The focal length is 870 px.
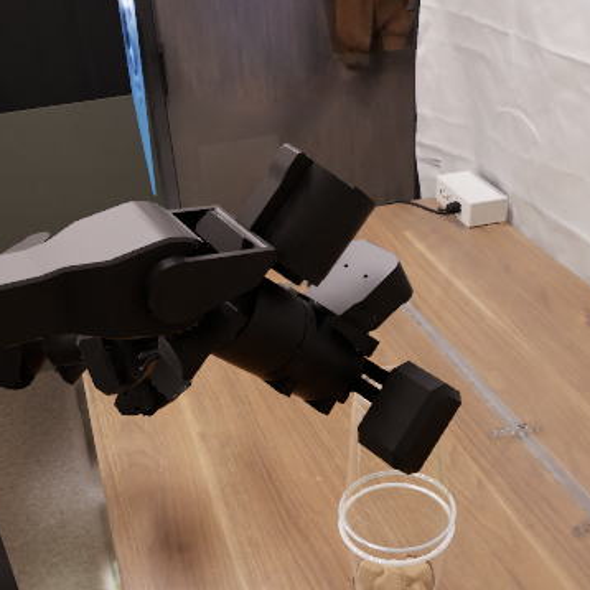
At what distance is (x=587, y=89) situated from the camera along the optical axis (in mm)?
1194

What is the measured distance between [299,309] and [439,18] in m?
1.186

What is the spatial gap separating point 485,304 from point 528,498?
1.344 ft

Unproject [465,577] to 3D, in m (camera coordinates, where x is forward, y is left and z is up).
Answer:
(0.810, -0.161, -0.268)

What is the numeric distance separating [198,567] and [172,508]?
0.308ft

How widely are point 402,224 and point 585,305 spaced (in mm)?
382

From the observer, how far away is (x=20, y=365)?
852mm

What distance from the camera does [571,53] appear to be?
3.962 feet

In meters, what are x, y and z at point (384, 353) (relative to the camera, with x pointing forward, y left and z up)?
(1.158, -0.120, -0.079)

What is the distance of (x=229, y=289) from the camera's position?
0.472 meters

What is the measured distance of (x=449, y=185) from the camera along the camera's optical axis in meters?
1.527

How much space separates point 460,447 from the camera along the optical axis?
0.978 metres

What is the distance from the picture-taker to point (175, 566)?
0.849 metres

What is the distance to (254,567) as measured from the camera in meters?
0.840
